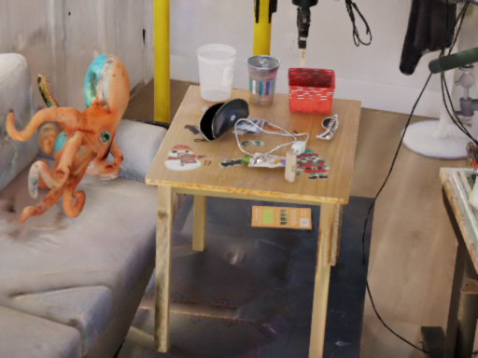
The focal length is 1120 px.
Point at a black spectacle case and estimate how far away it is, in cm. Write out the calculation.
Location: (210, 122)
Edge pixels: (199, 132), (245, 100)
Span in the image = sqrt((245 - 199)^2 + (132 - 100)^2) = 56 px
True span ≈ 15.7 cm
Depth = focal length * true span / span in the image = 1120 * 15.7 / 56 = 314.0 cm
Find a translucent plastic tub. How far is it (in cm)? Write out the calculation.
Location: (213, 73)
Edge pixels: (216, 42), (216, 101)
Span in the image = 101 - 42 = 59 px
True span ≈ 17.4 cm
Depth = focal length * true span / span in the image = 1120 * 17.4 / 59 = 330.3 cm
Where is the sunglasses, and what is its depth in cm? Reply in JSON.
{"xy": [328, 121], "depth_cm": 309.6}
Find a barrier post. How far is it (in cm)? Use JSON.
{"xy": [161, 54], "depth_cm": 434.3}
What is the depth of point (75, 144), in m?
3.680
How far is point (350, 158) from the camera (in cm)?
292.8
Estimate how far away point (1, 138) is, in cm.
373.2
